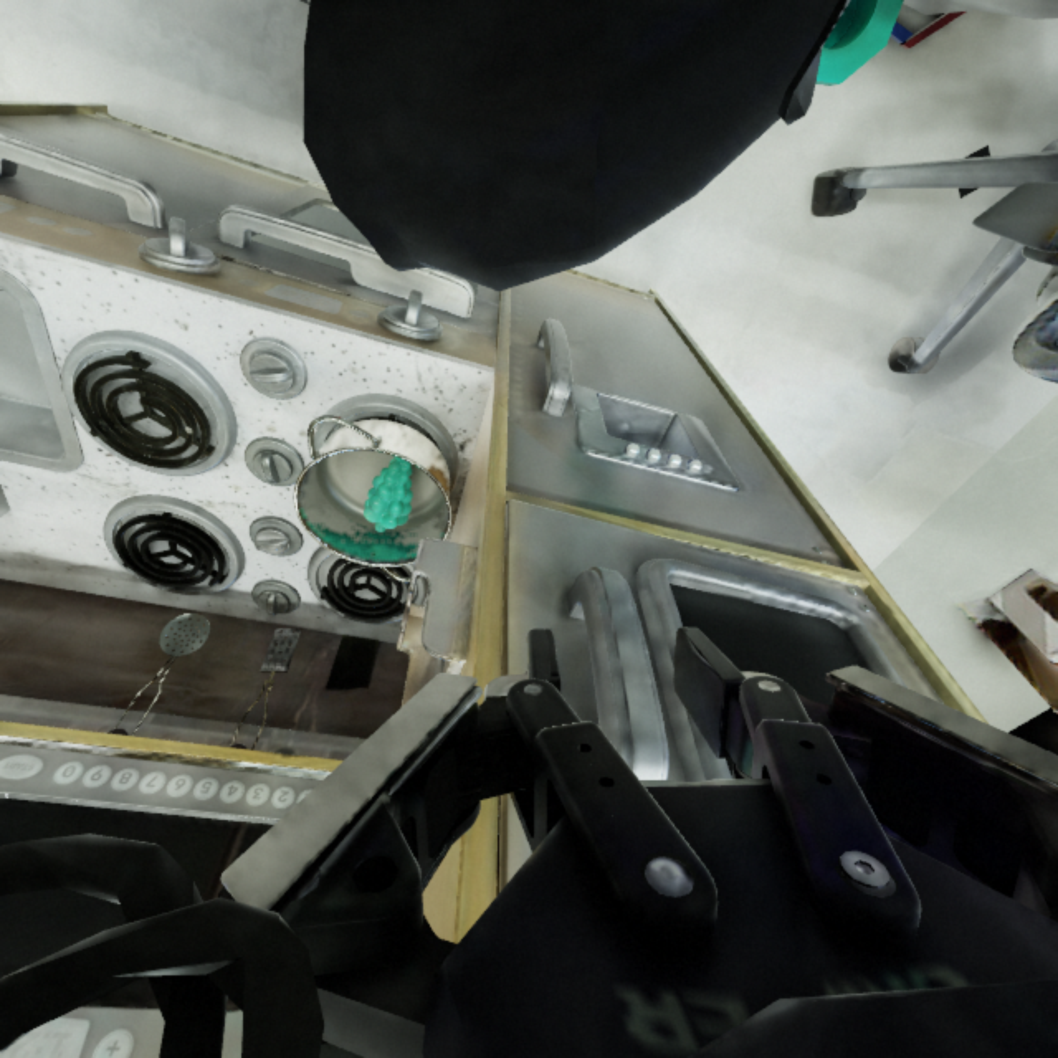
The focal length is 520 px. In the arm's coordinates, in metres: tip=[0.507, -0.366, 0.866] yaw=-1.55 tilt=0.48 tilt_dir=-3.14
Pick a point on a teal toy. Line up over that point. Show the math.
Teal toy: pixel (390, 481)
Spot straight below the gripper: (533, 212)
Error right in the picture ≈ -0.139 m
Error up in the picture ≈ -0.120 m
Picture right, in the arm's axes = (cos(yaw), sin(yaw)) = (cos(-1.55), sin(-1.55)) = (0.021, -1.000)
Picture up, in the arm's axes = (-sin(yaw), cos(yaw)) = (1.000, 0.021)
Move = error right * picture right + error up * picture up = -0.139 * (0.021, -1.000) + (-0.120) * (1.000, 0.021) = (-0.123, 0.136) m
Target = tip + move = (0.507, -0.366) + (-0.123, 0.136) = (0.384, -0.230) m
Distance to move = sqrt((-0.123)^2 + 0.136^2) = 0.183 m
Lined up already (within 0.02 m)? 0.183 >= 0.02, so no
